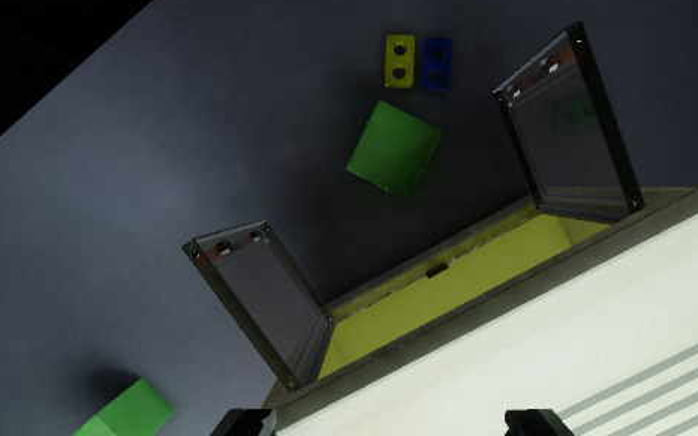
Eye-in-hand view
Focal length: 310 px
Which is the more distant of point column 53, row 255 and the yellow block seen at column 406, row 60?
Point column 53, row 255
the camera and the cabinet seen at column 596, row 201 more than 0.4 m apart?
No
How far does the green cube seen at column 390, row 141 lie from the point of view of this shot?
23.2 cm
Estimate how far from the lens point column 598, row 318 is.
13.2 cm
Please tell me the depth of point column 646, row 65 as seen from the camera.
25.6 cm
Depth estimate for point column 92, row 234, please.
33.7 cm
